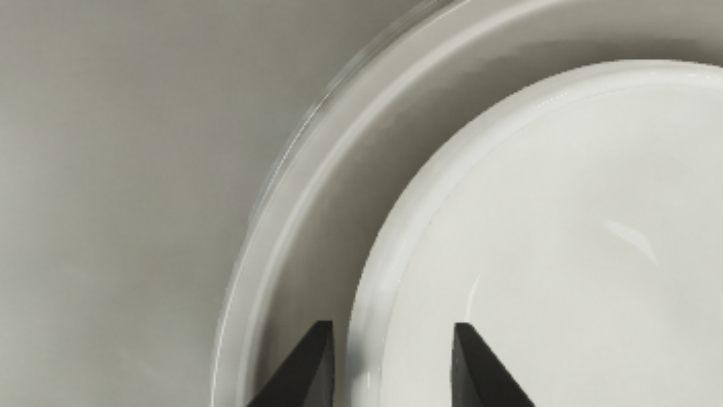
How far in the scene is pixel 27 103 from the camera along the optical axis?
0.150m

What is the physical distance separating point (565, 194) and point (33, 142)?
0.139 meters

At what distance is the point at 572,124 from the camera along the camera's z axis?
4.86 inches

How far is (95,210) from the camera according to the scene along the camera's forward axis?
0.157 m

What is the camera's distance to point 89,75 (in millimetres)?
149

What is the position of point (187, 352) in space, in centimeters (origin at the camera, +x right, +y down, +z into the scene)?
(-4.8, 4.1, 16.7)

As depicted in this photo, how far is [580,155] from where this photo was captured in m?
0.134

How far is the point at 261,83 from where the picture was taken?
0.153m

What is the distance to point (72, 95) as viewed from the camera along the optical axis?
0.150 meters

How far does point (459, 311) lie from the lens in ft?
0.471

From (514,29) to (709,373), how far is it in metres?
0.107

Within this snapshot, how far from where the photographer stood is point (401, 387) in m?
0.127

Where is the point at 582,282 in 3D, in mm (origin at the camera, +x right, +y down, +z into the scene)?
(59, 20, 149)

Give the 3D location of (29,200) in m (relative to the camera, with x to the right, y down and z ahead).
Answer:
(-0.087, -0.002, 0.155)

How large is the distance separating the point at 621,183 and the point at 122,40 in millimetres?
134
